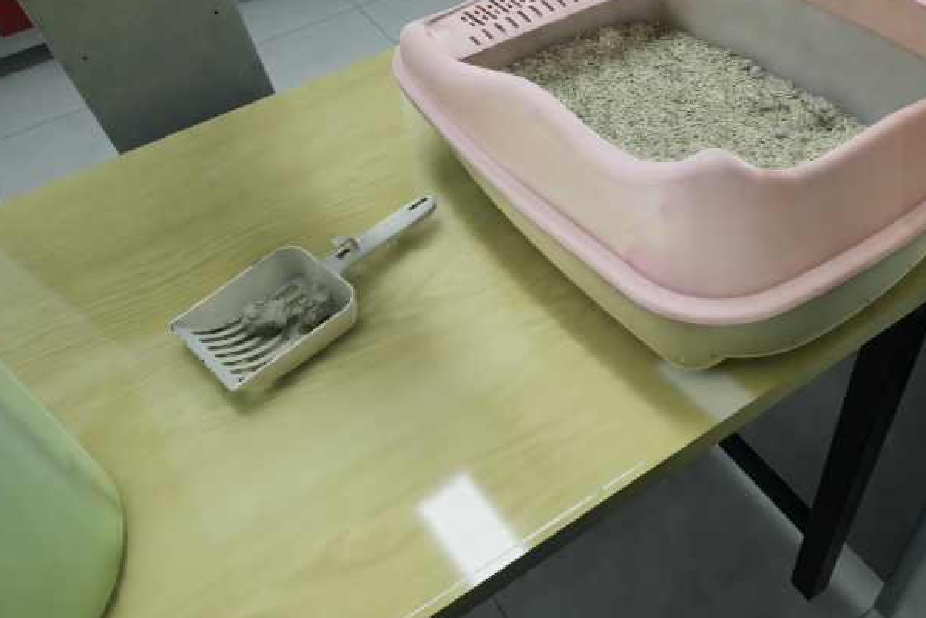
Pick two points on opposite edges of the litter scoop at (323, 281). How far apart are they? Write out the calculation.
Real size ~ 21.3 cm
Opposite edges: (205, 363), (436, 204)
Size in pixels = sqrt((436 - 205)**2 + (363 - 204)**2) = 280 px
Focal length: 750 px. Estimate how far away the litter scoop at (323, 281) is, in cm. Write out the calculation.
Depth = focal length * real size / size in pixels = 750 * 21.3 / 280 = 57.1 cm
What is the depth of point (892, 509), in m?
0.960
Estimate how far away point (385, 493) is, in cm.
48.0
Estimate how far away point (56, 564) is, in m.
0.402
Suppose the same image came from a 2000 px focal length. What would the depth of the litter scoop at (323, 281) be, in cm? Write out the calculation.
Depth = focal length * real size / size in pixels = 2000 * 21.3 / 280 = 152.1 cm
